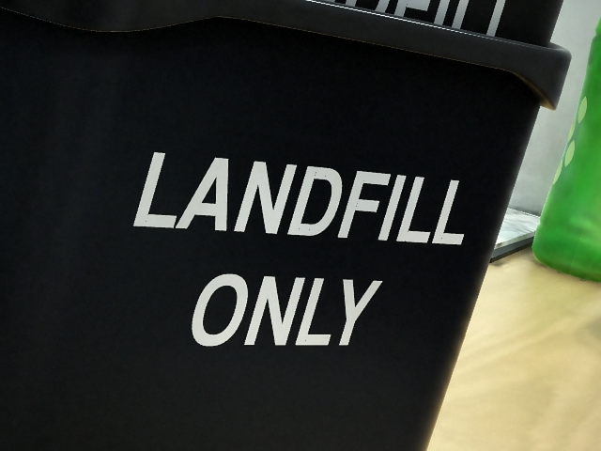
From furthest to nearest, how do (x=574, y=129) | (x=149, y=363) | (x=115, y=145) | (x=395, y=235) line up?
(x=574, y=129) > (x=395, y=235) > (x=149, y=363) > (x=115, y=145)

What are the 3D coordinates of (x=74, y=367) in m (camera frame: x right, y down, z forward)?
(-0.051, 0.032, 0.416)

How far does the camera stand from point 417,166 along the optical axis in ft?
1.535

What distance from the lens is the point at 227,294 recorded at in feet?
1.442

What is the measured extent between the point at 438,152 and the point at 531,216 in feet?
2.693

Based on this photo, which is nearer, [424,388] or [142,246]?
[142,246]

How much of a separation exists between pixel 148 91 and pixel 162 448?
9.2 centimetres

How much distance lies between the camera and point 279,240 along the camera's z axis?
444mm

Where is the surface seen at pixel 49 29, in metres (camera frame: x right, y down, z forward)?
(-0.053, -0.042, 0.392)

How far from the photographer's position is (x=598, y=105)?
44.15 inches

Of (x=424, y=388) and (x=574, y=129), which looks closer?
(x=424, y=388)

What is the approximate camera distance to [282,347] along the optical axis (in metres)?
0.458

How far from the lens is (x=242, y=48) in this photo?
41.5 centimetres

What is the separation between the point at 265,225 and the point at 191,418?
50 millimetres

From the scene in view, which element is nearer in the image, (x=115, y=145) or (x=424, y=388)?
(x=115, y=145)

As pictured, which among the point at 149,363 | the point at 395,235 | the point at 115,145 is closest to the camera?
the point at 115,145

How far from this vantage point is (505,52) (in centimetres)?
46.9

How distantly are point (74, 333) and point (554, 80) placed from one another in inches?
6.03

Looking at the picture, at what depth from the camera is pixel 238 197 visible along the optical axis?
1.413 feet

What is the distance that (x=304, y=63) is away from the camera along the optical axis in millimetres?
429

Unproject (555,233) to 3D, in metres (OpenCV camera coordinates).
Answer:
(0.157, 0.005, 1.138)

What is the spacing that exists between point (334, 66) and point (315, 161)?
0.024 metres

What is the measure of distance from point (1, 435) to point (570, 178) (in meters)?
0.760
